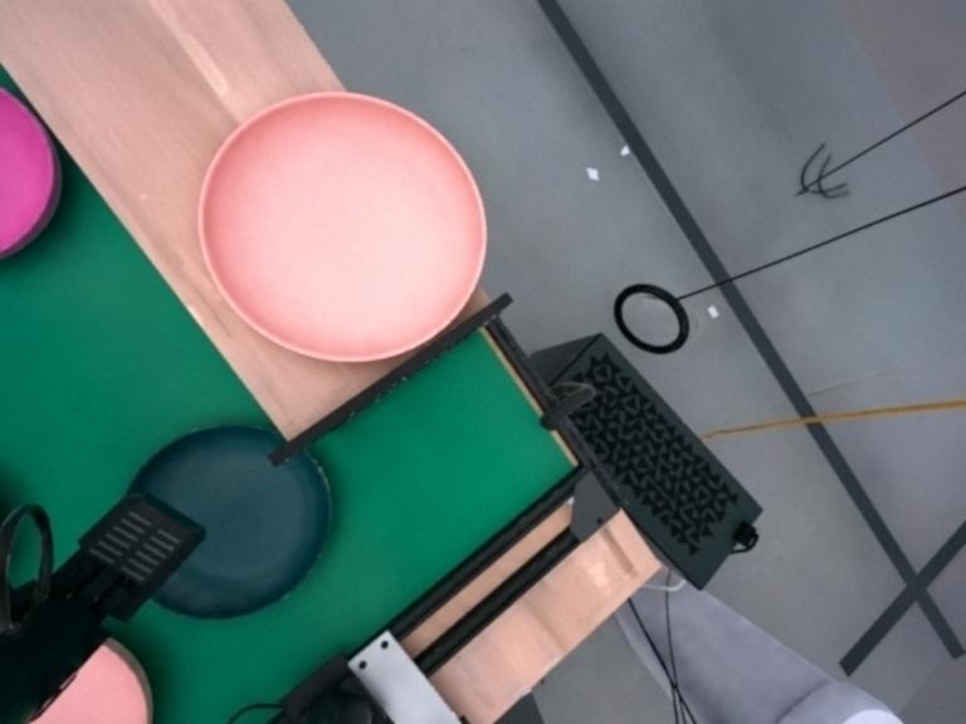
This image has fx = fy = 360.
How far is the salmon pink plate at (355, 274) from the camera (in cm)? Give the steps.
Physical size ≈ 19.9 cm
Opposite edges: (282, 345), (401, 108)
Apparent size = sqrt((401 - 282)^2 + (345 - 108)^2) = 265 px
Depth = focal length * physical size / apparent size = 360 * 19.9 / 265 = 27.0 cm
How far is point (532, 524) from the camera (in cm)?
44.4
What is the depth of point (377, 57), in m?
1.209
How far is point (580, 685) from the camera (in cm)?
123.7
